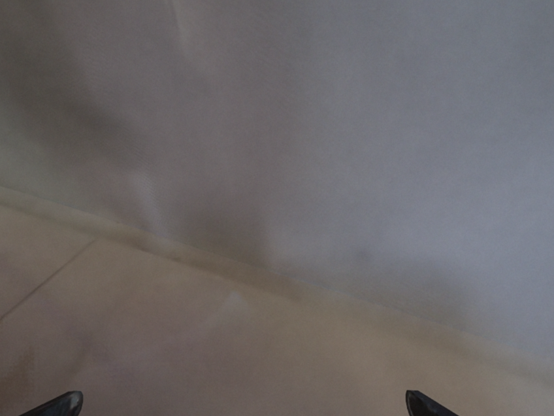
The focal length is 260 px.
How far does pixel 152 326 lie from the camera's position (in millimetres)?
201

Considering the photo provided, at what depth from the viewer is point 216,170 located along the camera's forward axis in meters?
0.19

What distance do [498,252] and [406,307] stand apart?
0.08m

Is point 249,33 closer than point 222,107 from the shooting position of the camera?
Yes

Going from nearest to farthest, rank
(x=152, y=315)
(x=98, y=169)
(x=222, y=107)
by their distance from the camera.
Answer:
1. (x=222, y=107)
2. (x=152, y=315)
3. (x=98, y=169)

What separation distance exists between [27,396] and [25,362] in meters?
0.03

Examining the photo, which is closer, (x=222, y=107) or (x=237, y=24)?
(x=237, y=24)

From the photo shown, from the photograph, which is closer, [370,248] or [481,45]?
[481,45]

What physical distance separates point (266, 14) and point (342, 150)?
3.00 inches

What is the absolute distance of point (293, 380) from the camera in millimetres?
176

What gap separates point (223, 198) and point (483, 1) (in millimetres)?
174

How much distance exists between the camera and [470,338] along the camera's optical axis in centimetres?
20.2

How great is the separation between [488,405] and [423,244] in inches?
4.38

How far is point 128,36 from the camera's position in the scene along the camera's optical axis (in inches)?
5.96

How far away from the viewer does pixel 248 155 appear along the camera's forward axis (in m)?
0.17

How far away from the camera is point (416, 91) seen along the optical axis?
12.2cm

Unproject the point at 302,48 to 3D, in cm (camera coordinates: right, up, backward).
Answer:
(1.2, 7.6, -12.7)

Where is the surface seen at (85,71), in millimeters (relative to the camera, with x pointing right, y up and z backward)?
(-131, 93, -177)

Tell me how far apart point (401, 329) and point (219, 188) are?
0.18 metres

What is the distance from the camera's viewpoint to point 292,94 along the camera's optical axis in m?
0.14

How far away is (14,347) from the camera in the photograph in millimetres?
185

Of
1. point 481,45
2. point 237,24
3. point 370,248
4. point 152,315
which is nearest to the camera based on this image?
point 481,45

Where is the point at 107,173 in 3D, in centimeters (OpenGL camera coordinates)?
(-15.8, 3.2, -23.9)
